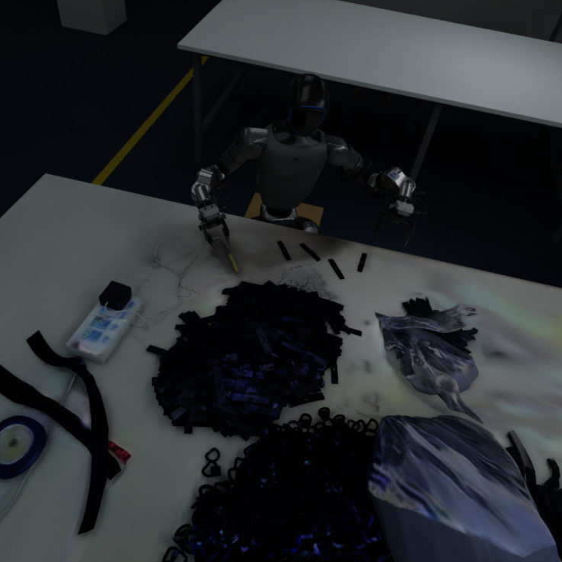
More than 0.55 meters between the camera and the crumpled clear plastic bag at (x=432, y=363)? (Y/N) Y.
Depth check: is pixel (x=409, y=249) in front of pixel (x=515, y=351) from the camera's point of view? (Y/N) N.
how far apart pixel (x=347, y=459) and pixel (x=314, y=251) ~0.74 meters.
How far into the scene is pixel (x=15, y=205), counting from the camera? ~1.62 meters.
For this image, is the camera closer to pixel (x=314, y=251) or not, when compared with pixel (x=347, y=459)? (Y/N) N.
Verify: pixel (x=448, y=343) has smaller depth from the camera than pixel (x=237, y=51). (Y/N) Y.
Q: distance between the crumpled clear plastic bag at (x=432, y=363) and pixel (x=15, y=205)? ~1.41 meters.
